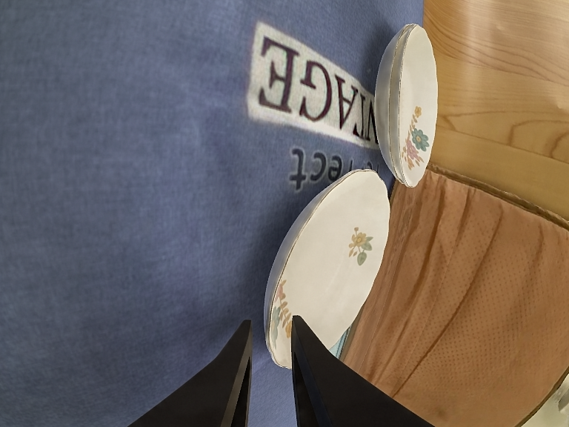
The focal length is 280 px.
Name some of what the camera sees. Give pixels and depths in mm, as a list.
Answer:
- white floral plate (338, 252): 165 mm

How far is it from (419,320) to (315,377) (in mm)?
295

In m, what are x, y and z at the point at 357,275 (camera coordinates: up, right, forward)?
(-0.043, 0.050, 0.184)

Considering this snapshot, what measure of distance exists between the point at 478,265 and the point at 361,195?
0.20 meters

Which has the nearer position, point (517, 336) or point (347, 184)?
point (347, 184)

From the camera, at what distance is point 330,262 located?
0.16 meters

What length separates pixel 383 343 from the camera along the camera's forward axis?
12.23 inches

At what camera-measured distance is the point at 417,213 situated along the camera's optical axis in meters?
0.27

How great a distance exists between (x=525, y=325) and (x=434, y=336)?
0.11 meters

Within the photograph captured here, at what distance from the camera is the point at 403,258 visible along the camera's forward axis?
0.905 ft

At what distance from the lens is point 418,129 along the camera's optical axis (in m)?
0.20

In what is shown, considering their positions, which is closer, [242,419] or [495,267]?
[242,419]

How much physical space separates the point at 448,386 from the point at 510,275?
0.548 feet

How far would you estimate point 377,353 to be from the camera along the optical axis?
12.41 inches

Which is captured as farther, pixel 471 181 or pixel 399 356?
pixel 399 356

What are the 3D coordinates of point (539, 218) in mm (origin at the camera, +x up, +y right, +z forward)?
(-5, 264, 202)

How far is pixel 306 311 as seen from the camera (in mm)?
155

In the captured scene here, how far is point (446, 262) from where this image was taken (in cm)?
26.8
